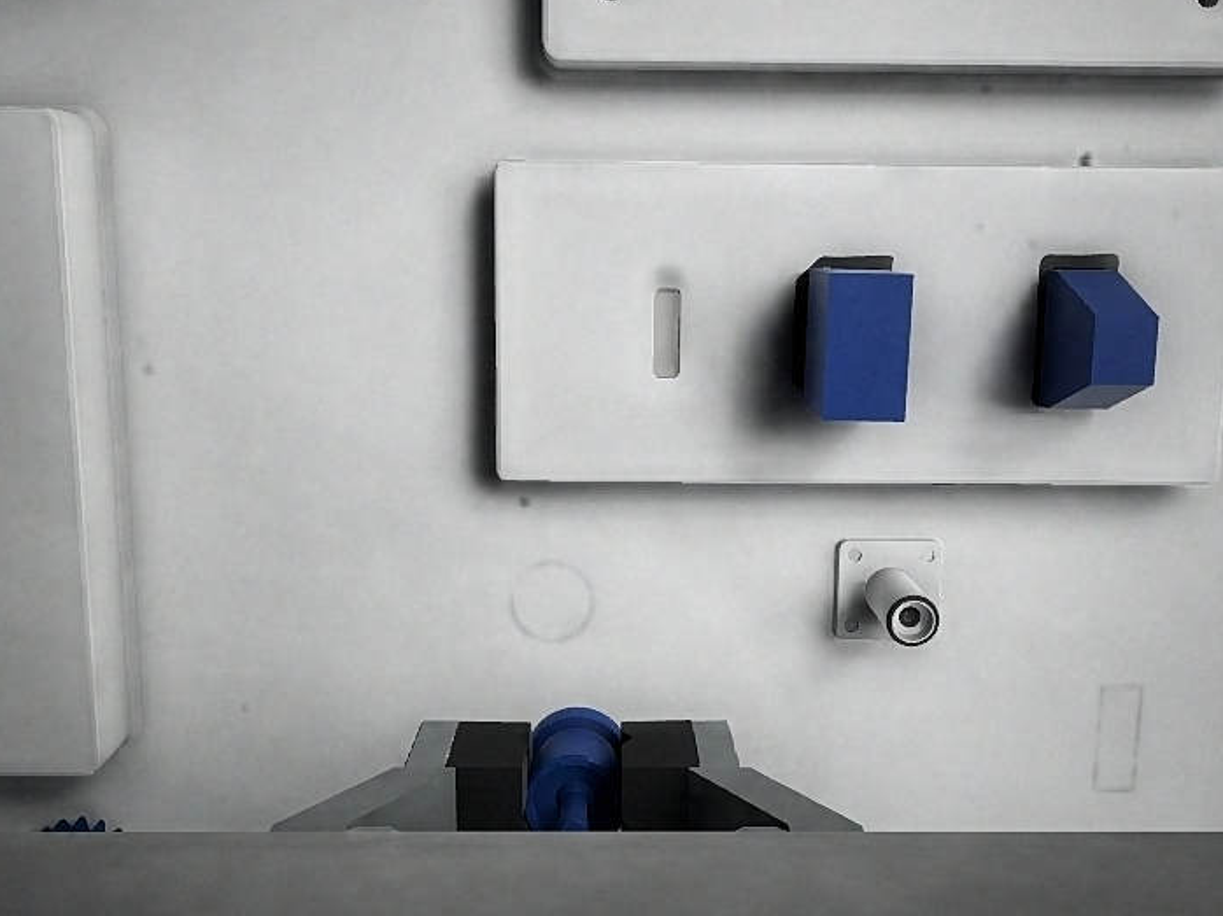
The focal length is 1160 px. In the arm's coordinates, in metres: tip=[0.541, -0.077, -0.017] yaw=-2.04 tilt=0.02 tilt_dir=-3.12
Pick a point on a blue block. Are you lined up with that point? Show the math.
Blue block: at (850, 330)
Going straight down, the gripper lands at: (581, 659)
Error right in the image ≈ 0.038 m
Error up in the image ≈ 0.060 m
Image right, in the arm's axes = (cos(yaw), sin(yaw)) = (cos(-2.04), sin(-2.04)) = (-0.452, -0.892)
Image up, in the arm's axes = (-sin(yaw), cos(yaw)) = (0.892, -0.452)
Move = error right × image right + error up × image up = 0.038 × (-0.452, -0.892) + 0.060 × (0.892, -0.452) = (0.036, -0.061) m
New position = tip + move = (0.541, -0.077) + (0.036, -0.061) = (0.577, -0.138) m
Length of the move = √(0.036² + (-0.061)²) = 0.071 m
Lined up (within 0.02 m)? 0.071 ≥ 0.02, so no
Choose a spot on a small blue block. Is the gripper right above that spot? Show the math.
Small blue block: at (1109, 340)
Going straight down, the gripper lands at: (581, 659)
Error right in the image ≈ 0.075 m
Error up in the image ≈ 0.058 m
Image right, in the arm's axes = (cos(yaw), sin(yaw)) = (cos(-2.04), sin(-2.04)) = (-0.452, -0.892)
Image up, in the arm's axes = (-sin(yaw), cos(yaw)) = (0.892, -0.452)
Move = error right × image right + error up × image up = 0.075 × (-0.452, -0.892) + 0.058 × (0.892, -0.452) = (0.018, -0.093) m
New position = tip + move = (0.541, -0.077) + (0.018, -0.093) = (0.559, -0.170) m
Length of the move = √(0.018² + (-0.093)²) = 0.095 m
Lined up (within 0.02 m)? 0.095 ≥ 0.02, so no
